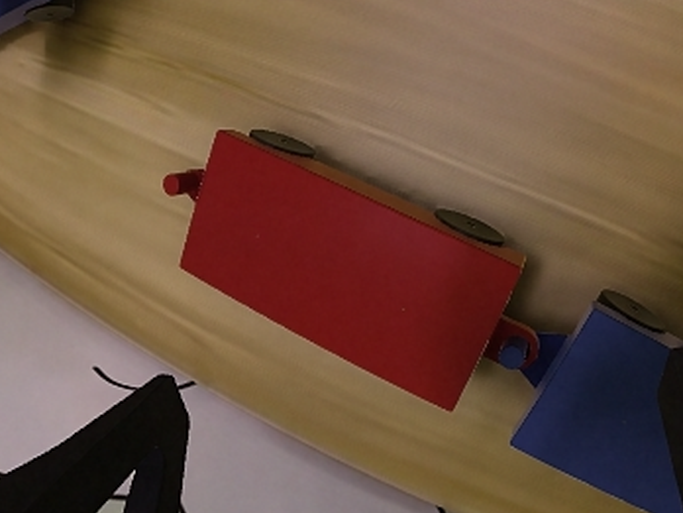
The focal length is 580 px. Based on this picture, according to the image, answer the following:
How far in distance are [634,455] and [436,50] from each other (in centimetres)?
20.4

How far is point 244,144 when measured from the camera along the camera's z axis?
25.4cm

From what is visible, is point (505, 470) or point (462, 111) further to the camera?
point (505, 470)

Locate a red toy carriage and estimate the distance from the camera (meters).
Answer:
[320,264], 0.252 meters

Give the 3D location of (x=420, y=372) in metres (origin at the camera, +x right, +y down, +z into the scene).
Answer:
(0.034, 0.050, 0.245)

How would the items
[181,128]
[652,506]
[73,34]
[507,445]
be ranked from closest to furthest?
[652,506], [507,445], [181,128], [73,34]

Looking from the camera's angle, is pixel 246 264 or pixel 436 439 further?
pixel 436 439

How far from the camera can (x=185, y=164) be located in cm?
32.3

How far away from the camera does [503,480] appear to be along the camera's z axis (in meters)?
0.290

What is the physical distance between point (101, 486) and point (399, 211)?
175 mm

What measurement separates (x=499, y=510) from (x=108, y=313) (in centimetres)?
27.4

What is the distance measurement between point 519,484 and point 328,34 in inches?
10.06

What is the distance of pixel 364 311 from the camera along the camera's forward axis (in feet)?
0.816

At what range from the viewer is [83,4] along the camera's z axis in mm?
333

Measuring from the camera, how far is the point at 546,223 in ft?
0.836

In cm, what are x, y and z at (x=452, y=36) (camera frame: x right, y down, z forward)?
(5.1, -10.2, 25.3)

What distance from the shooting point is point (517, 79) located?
24.6 centimetres

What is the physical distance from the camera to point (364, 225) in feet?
0.789
